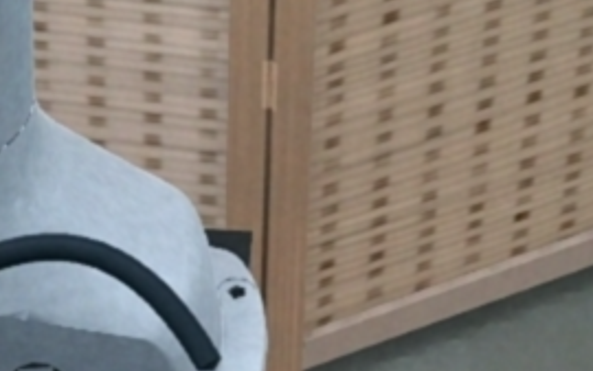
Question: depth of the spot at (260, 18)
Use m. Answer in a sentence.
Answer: The depth at the spot at (260, 18) is 2.25 m.

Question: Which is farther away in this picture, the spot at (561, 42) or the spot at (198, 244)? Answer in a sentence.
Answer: Looking at the spot at (561, 42) and the spot at (198, 244), the one further back is the spot at (561, 42).

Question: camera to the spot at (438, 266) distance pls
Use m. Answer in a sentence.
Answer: By my estimate, the spot at (438, 266) is 2.47 m from the camera.

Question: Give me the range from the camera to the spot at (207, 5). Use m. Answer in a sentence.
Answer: Measured from the camera, the spot at (207, 5) is 2.26 m away.

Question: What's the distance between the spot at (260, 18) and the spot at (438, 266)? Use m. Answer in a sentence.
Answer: Measured point to point, the spot at (260, 18) and the spot at (438, 266) are 0.32 m apart.

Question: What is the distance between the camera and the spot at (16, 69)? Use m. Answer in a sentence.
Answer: The distance between the lens and the spot at (16, 69) is 1.28 m.

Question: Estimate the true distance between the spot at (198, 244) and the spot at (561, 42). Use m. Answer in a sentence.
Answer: Between the spot at (198, 244) and the spot at (561, 42), the distance is 1.05 m.

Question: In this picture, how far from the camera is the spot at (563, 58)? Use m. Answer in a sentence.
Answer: The camera's distance to the spot at (563, 58) comes out to 2.40 m.

